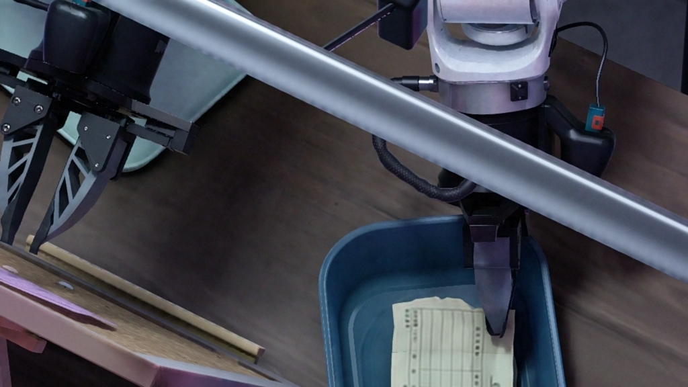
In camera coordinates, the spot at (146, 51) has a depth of one hundred sixty-five centimetres.
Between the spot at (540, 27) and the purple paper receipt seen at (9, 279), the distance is forty-two centimetres.
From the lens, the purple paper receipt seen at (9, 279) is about one hundred sixty-six centimetres away.
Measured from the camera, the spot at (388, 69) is two hundred eleven centimetres away.
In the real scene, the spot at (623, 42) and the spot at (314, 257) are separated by one hundred six centimetres, point to point.
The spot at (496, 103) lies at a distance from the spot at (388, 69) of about twenty-eight centimetres.
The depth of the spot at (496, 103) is one hundred eighty-four centimetres.
